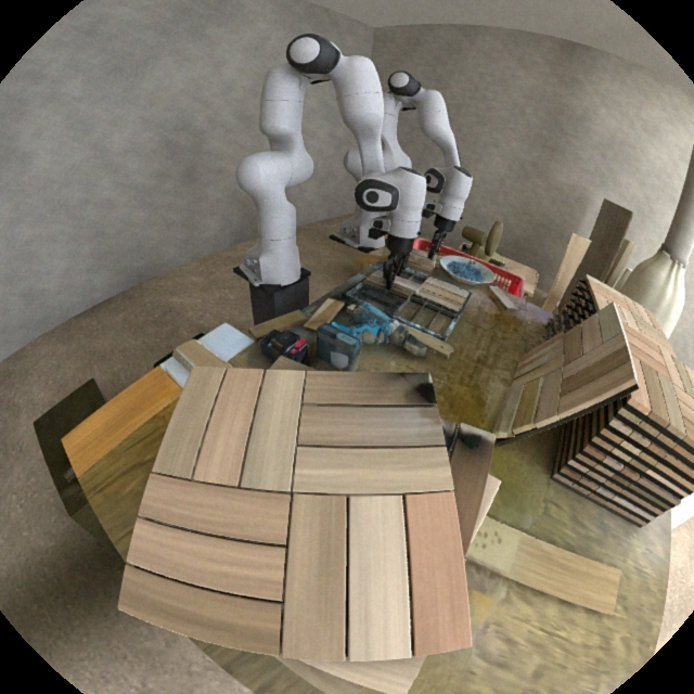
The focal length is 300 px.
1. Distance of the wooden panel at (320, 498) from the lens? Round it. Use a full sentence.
The depth of the wooden panel at (320, 498) is 9 inches.
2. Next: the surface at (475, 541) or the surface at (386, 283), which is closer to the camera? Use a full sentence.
Of the surface at (386, 283) and the surface at (475, 541), the one nearer the lens is the surface at (475, 541).
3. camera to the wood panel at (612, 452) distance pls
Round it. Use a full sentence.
Relative to the camera, the wood panel at (612, 452) sits at a depth of 13 inches.
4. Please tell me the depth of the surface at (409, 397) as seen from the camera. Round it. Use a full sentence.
The z-distance from the camera to the surface at (409, 397) is 12 inches.
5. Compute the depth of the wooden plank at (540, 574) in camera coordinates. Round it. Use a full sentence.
Relative to the camera, the wooden plank at (540, 574) sits at a depth of 12 inches.
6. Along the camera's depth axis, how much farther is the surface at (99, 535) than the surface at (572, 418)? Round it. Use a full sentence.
Along the optical axis, the surface at (99, 535) is offset behind the surface at (572, 418) by 12 inches.
